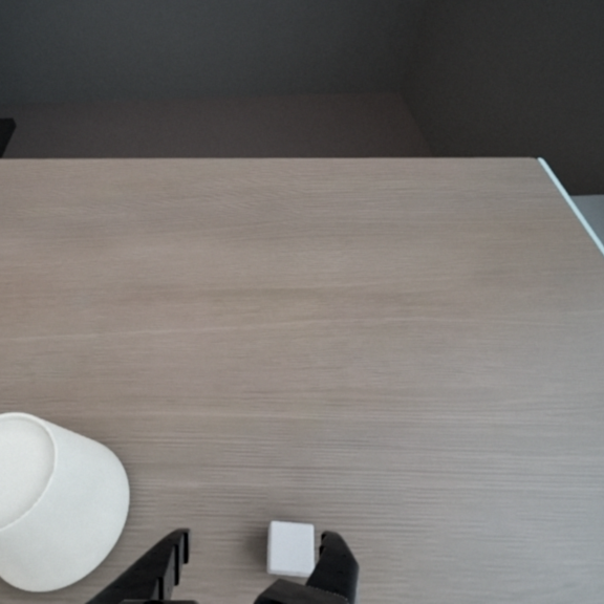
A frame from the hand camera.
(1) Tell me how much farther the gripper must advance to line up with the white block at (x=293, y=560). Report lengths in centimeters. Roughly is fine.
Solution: 3 centimeters
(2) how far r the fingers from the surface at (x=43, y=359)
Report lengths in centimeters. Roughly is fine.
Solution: 17 centimeters
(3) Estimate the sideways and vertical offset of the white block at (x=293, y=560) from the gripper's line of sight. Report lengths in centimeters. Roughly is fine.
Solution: right 3 centimeters, then down 3 centimeters
